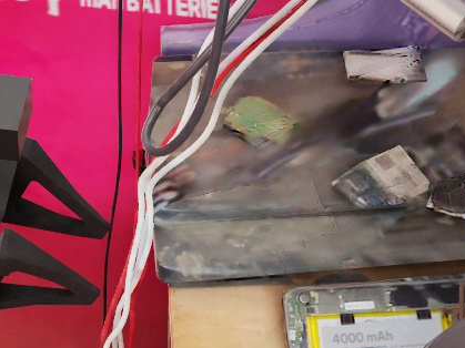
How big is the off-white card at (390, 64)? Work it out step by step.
Actual size ~ 6.0 cm
Endpoints: (346, 68), (422, 62)
Size in the image = sqrt((422 - 346)**2 + (68 - 62)**2) = 76 px
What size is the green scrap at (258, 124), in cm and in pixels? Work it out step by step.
Actual size ~ 4.6 cm
Endpoints: (228, 106), (278, 136)
Size in the image = sqrt((278 - 228)**2 + (136 - 106)**2) = 58 px
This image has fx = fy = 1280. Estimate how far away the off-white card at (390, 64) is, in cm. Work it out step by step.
Depth = focal length * actual size / size in the image = 1280 * 6.0 / 76 = 101.1 cm
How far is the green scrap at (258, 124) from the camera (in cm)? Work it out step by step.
Depth = focal length * actual size / size in the image = 1280 * 4.6 / 58 = 101.5 cm
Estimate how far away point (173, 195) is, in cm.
91.5
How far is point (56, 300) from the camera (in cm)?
77.8
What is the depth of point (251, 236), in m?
0.906
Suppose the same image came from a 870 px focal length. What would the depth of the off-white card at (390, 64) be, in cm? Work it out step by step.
Depth = focal length * actual size / size in the image = 870 * 6.0 / 76 = 68.7 cm
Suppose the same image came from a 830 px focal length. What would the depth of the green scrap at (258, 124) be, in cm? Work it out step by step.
Depth = focal length * actual size / size in the image = 830 * 4.6 / 58 = 65.8 cm
